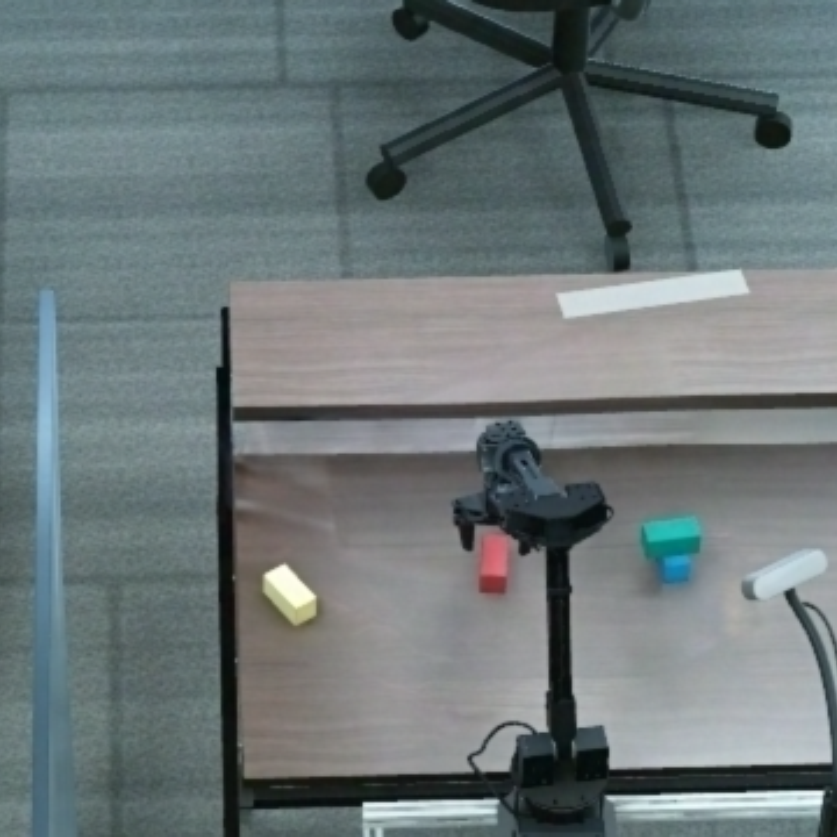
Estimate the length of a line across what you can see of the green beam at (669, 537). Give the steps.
Physical size ≈ 6.4 cm
Edge pixels: (641, 541), (699, 534)
Size in pixels = sqrt((699 - 641)^2 + (541 - 534)^2) = 58 px
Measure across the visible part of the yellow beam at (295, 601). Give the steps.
Physical size ≈ 6.8 cm
Edge pixels: (269, 571), (311, 618)
Size in pixels = sqrt((311 - 269)^2 + (618 - 571)^2) = 63 px
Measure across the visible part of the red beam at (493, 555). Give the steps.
Physical size ≈ 6.7 cm
Edge pixels: (492, 592), (495, 534)
Size in pixels = sqrt((495 - 492)^2 + (592 - 534)^2) = 58 px
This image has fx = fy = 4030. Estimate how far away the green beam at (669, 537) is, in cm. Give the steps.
Distance = focal length * physical size / size in pixels = 4030 * 6.4 / 58 = 444.7 cm
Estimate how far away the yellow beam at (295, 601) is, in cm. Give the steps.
Distance = focal length * physical size / size in pixels = 4030 * 6.8 / 63 = 435.0 cm
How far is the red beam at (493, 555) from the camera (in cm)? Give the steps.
Distance = focal length * physical size / size in pixels = 4030 * 6.7 / 58 = 465.5 cm
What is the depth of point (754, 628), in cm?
437.4
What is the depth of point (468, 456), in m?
4.550
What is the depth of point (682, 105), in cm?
607.0
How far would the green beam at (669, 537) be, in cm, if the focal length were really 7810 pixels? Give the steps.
Distance = focal length * physical size / size in pixels = 7810 * 6.4 / 58 = 861.8 cm
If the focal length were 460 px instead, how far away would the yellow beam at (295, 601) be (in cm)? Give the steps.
Distance = focal length * physical size / size in pixels = 460 * 6.8 / 63 = 49.7 cm
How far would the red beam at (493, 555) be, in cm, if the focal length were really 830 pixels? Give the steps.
Distance = focal length * physical size / size in pixels = 830 * 6.7 / 58 = 95.9 cm
